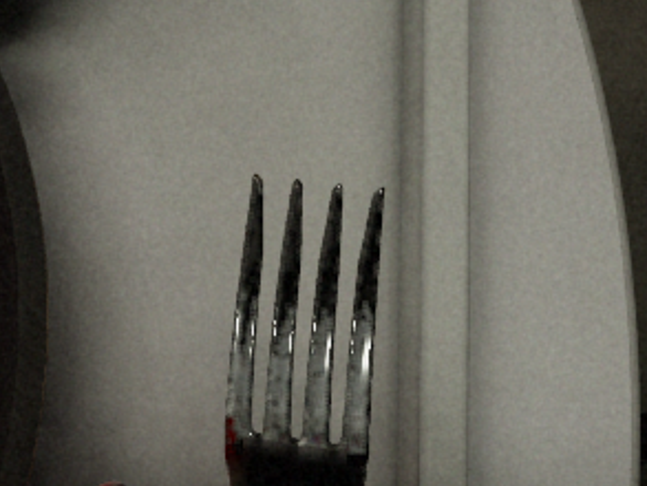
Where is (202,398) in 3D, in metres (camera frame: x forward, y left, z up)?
(0.279, 0.033, -0.043)

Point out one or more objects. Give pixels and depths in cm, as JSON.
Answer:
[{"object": "fork", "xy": [316, 476], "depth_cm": 17.0}]

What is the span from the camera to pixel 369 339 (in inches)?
6.26

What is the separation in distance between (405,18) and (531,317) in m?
0.092

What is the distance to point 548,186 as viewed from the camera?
0.300 metres

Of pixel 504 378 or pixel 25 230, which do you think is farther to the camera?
pixel 504 378

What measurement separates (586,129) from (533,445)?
93 millimetres

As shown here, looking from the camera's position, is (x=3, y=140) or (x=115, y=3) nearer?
(x=3, y=140)

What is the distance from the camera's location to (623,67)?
108.4cm

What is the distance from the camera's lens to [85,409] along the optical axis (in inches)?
10.93

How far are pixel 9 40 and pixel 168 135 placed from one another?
0.179ft

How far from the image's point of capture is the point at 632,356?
0.291 metres

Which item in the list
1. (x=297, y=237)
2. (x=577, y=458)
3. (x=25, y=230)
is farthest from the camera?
(x=577, y=458)

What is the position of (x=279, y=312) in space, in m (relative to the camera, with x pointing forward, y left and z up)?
(0.160, 0.007, -0.011)

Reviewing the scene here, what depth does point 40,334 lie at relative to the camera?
0.739 ft

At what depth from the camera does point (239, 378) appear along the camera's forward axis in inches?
6.45

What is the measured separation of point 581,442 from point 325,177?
0.337 ft

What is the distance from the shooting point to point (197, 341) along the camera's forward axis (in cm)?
28.2
